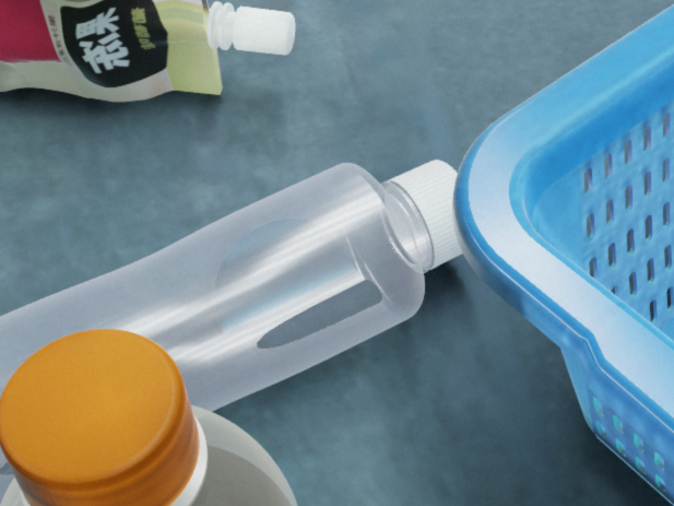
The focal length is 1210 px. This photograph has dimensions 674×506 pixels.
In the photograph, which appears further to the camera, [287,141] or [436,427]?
[287,141]

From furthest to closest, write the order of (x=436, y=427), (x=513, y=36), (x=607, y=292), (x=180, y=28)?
(x=513, y=36), (x=180, y=28), (x=436, y=427), (x=607, y=292)

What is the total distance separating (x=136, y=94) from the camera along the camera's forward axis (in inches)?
18.39

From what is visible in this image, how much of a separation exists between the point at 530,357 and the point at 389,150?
0.342 feet

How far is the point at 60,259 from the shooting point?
1.379 ft

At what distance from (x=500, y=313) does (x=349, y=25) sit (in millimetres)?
157

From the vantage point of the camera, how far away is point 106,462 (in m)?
0.189

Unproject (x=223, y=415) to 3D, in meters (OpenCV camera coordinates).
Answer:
(-0.035, 0.050, 0.375)

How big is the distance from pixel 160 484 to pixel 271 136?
271 mm

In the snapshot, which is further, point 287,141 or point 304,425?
point 287,141

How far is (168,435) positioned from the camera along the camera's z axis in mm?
192

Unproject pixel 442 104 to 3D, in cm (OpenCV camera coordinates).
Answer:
(4.1, -5.7, 46.0)

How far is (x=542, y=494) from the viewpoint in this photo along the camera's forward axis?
1.152 feet

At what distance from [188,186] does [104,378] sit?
245 millimetres

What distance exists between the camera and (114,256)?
420mm

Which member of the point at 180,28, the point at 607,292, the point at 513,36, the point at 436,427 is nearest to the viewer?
the point at 607,292

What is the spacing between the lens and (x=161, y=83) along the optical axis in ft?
1.535

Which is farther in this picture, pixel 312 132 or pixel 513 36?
pixel 513 36

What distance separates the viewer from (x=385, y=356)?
386mm

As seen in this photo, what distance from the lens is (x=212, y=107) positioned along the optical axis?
466 millimetres

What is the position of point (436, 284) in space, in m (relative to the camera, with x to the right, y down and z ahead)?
(0.033, 0.011, 0.404)

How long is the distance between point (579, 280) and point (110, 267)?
19.8cm

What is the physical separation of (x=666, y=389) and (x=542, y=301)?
3.4 centimetres
